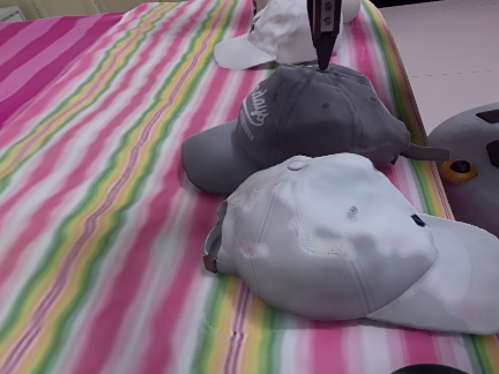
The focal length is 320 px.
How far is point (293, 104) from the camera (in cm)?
35.3
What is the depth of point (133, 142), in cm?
51.6
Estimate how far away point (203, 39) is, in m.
0.78
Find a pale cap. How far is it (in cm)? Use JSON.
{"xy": [319, 209], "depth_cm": 24.9}
